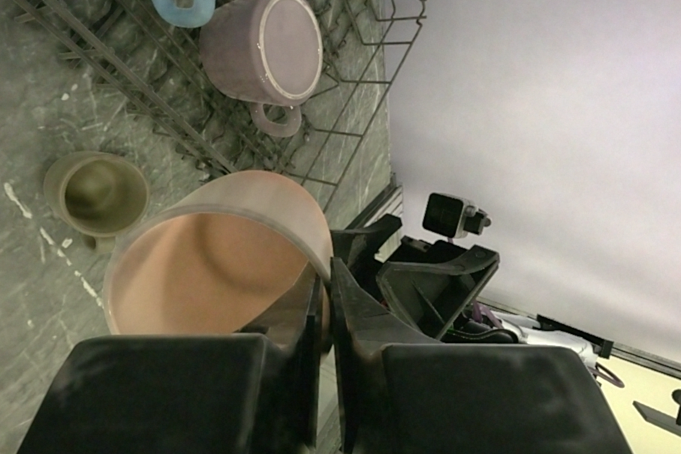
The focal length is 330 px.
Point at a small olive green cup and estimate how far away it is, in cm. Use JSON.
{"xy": [86, 199], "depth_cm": 28.9}
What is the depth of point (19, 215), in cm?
26.0
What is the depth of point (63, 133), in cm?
27.0
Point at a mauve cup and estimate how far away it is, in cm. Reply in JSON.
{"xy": [268, 62], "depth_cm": 29.8}
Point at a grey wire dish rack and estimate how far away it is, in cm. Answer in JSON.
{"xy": [220, 167], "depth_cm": 30.2}
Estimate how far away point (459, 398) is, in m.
0.031
